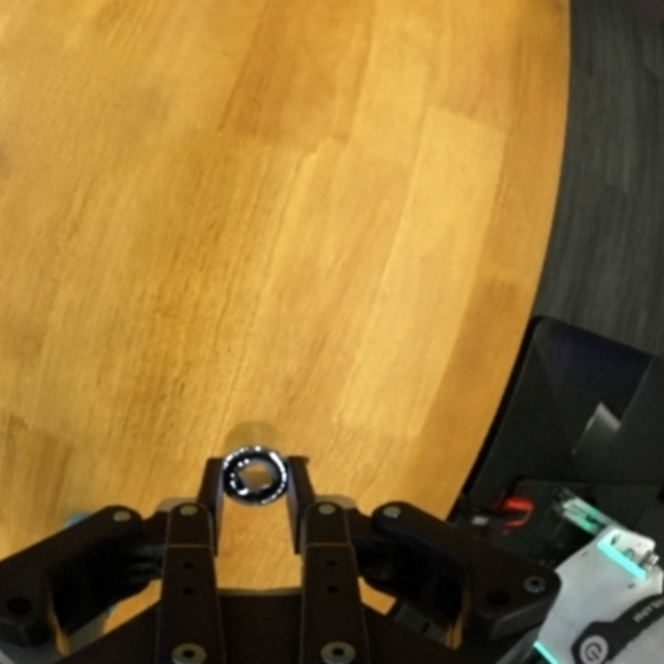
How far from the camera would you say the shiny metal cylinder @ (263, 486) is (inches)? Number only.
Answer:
6
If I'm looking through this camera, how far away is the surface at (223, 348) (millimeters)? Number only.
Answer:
306
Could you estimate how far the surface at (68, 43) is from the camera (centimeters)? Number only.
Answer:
24
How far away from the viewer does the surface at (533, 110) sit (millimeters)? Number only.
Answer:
326
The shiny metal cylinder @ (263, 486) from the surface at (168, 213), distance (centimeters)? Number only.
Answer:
21
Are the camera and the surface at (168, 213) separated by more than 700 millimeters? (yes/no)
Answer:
no
